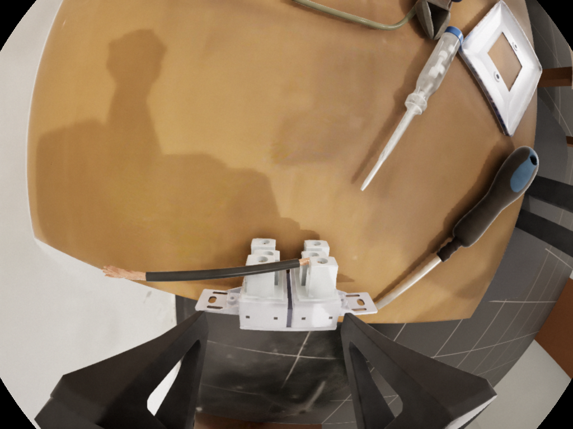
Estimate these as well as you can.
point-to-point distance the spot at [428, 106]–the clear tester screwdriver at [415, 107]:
21 millimetres.
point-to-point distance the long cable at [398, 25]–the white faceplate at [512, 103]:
116 millimetres.
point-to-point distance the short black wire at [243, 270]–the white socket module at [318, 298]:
37 millimetres.
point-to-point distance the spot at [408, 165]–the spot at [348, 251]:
62 millimetres.
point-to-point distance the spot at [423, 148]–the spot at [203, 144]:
123 millimetres.
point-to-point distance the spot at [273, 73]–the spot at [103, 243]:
153 millimetres.
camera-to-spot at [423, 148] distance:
112 millimetres.
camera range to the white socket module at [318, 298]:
98 millimetres.
